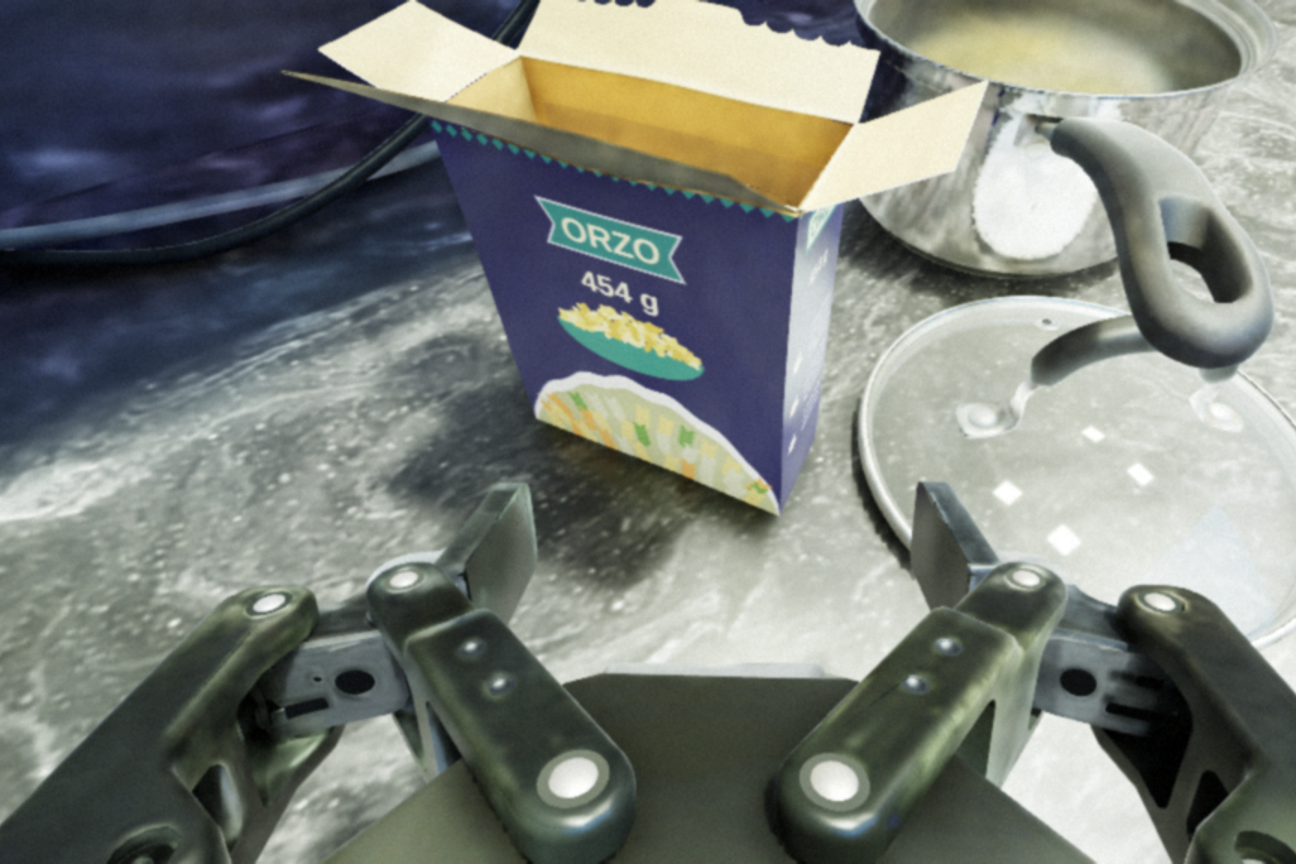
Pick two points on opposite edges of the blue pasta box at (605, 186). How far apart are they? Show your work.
Actual size ~ 12.5 cm
Edges: (338, 79), (835, 278)
Size in the image = sqrt((835 - 338)**2 + (278 - 79)**2) = 535 px
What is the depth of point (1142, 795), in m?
0.101
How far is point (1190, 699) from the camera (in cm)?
9.0
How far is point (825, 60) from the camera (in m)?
0.183
